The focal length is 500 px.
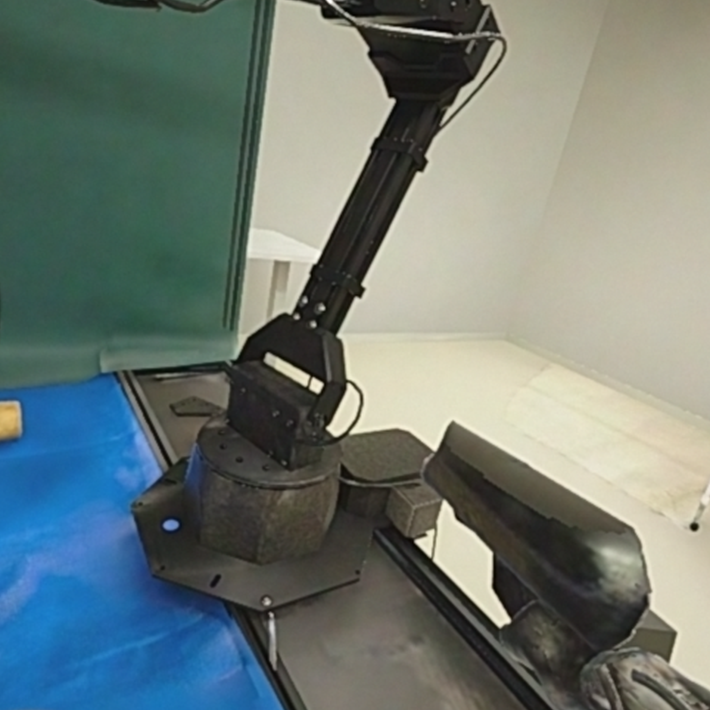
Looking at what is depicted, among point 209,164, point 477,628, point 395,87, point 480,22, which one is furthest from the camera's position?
point 209,164

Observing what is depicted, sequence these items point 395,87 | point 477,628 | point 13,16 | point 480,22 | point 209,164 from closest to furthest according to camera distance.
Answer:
1. point 480,22
2. point 477,628
3. point 395,87
4. point 13,16
5. point 209,164

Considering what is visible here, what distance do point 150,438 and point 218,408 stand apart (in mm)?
137

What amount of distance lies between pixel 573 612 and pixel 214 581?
0.279 m

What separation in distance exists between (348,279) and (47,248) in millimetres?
461

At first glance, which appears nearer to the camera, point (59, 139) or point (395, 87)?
point (395, 87)

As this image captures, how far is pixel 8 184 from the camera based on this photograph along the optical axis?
1.925 ft

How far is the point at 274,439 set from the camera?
1.291 feet

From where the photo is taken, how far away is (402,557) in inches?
18.26

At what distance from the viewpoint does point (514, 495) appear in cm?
17.3

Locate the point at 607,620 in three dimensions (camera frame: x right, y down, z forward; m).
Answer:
(0.077, 0.081, 0.153)

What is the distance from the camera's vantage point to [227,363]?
0.791 metres

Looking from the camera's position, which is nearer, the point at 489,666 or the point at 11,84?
the point at 489,666

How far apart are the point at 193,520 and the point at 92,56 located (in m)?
0.547

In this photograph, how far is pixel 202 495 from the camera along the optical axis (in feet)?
1.260

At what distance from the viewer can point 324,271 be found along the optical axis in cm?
40.4

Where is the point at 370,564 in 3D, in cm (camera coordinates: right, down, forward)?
(1.4, 19.4, 45.8)

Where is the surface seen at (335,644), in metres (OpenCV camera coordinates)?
(-0.015, 0.218, 0.371)

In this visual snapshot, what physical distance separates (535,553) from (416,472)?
1.054 ft

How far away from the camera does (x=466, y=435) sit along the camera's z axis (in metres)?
0.199

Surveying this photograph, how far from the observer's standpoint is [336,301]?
1.286 ft

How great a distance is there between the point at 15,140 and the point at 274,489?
20.56 inches

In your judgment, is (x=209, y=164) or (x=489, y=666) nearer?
(x=489, y=666)
